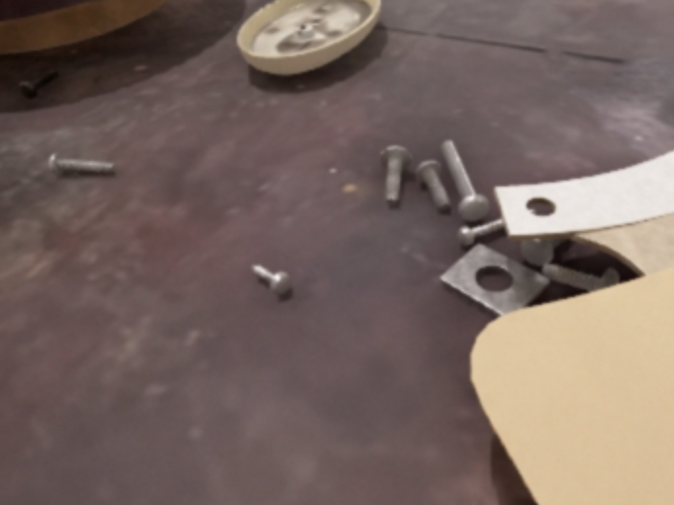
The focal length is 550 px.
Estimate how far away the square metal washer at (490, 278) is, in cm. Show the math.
Physical size ≈ 2.2 cm
Edges: (459, 260), (531, 302)
Apparent size = √((531 - 459)² + (302 - 260)²) = 83 px
Distance from the camera = focal length · physical size / apparent size = 550 · 2.2 / 83 = 14.6 cm
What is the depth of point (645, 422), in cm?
9.4
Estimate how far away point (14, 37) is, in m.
0.266
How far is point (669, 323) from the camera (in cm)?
10.8
